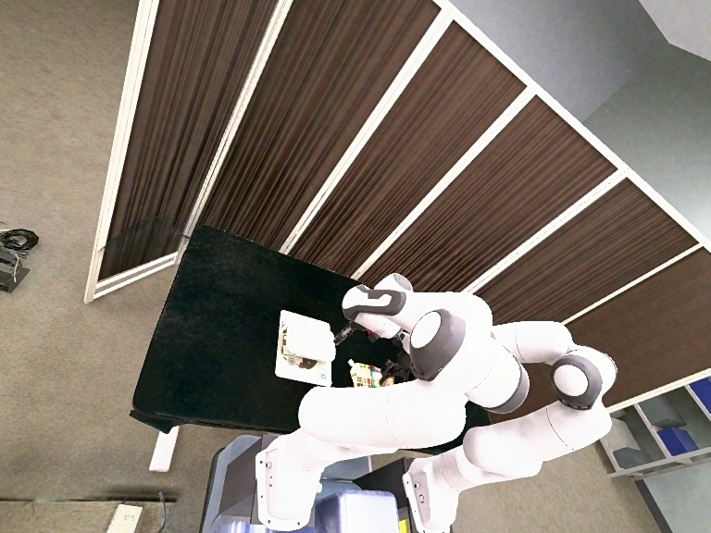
Tell me the distance from the camera to the surface at 616,170. A rough figure will do. Answer: 154 centimetres
depth check: the surface at 381,225 vs the surface at 561,350, which is farther Answer: The surface at 381,225
Depth check: which is nearer the camera, the surface at 613,239 or the surface at 185,72? Answer: The surface at 185,72
The surface at 548,163 is less than 200 centimetres from camera, true? Answer: Yes
Judging from the image, how far is the surface at 616,170 from the surface at 561,350? A rough figure will do. Answer: 111 centimetres
In this picture, how far from the camera is the surface at 211,179? A rough figure will do. Answer: 164 centimetres
What's the 3D distance the surface at 381,225 to the surface at 211,179? A rough figure will do. Answer: 96 centimetres
